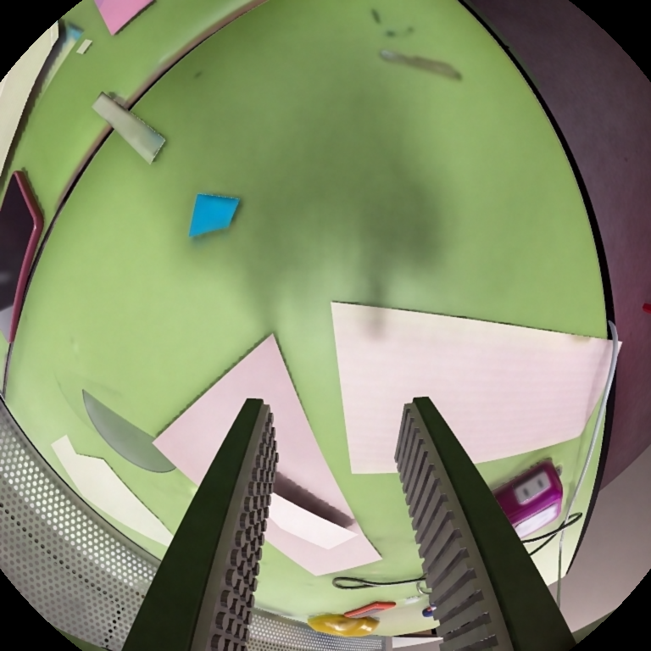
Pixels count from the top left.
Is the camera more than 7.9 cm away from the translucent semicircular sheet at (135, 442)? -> Yes.
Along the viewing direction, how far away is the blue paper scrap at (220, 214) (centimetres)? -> About 10.2 cm from the camera.
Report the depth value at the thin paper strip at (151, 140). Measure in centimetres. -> Depth: 9.1 cm.
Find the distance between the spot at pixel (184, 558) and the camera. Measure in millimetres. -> 29 mm from the camera.
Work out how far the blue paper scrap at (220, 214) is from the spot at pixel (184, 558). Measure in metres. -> About 0.112 m apart.
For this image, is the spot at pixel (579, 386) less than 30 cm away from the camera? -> Yes.
